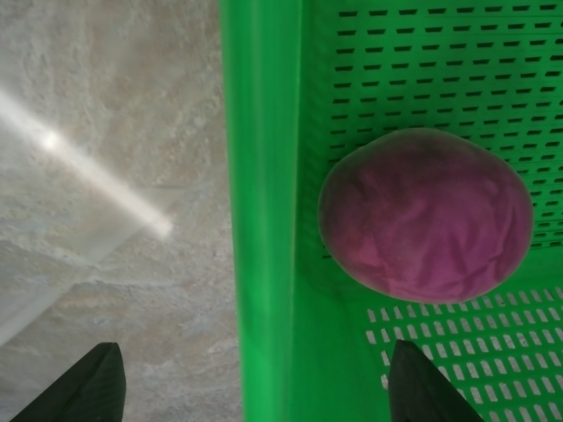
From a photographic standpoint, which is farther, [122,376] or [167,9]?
[167,9]

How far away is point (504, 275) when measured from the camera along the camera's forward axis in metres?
0.173

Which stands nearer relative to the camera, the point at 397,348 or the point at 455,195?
the point at 397,348

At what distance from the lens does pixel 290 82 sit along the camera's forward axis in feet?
0.311

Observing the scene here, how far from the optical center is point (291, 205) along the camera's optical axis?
11.2cm

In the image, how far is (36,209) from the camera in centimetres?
21.2

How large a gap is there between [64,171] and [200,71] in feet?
0.235

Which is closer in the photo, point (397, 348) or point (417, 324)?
point (397, 348)

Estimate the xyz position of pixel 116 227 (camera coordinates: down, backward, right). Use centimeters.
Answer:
(0.8, -22.4, -7.6)

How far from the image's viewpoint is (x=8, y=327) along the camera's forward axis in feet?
0.806

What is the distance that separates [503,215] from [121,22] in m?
0.149

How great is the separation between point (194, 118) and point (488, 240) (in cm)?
12.2

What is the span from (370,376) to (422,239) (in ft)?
0.322

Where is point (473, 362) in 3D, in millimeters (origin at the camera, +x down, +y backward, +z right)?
(74, -238, 93)

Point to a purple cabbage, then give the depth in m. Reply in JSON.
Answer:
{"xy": [421, 244], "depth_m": 0.160}

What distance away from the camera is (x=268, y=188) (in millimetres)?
106

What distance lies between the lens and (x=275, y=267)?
11.8cm

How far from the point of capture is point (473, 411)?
0.076 m

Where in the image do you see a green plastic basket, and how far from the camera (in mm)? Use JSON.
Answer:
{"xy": [305, 359], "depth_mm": 211}
